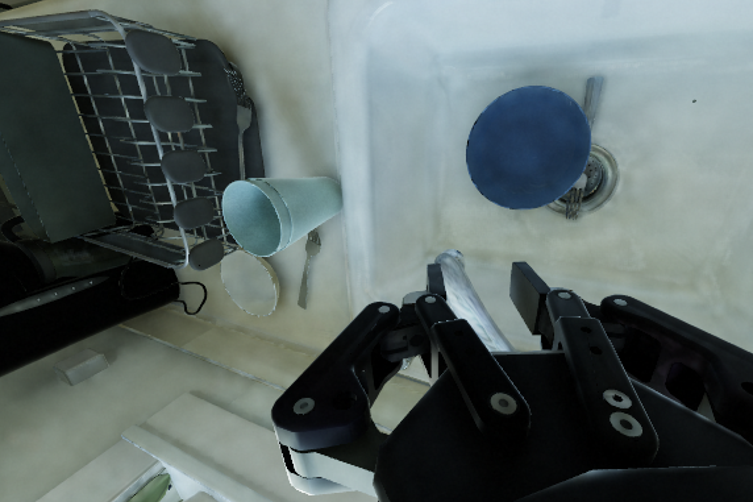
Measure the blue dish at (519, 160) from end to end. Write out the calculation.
Physical size: about 17.2 cm
Opposite edges: (466, 147), (591, 147)
Size in pixels = 591 - 466 = 125 px
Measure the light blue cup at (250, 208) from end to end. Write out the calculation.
Physical size: about 8.9 cm
Opposite edges: (233, 182), (279, 250)
Size in pixels = sqrt((279 - 233)^2 + (250 - 182)^2) = 82 px
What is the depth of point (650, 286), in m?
0.504
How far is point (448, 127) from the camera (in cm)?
53.5
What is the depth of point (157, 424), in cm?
48.7
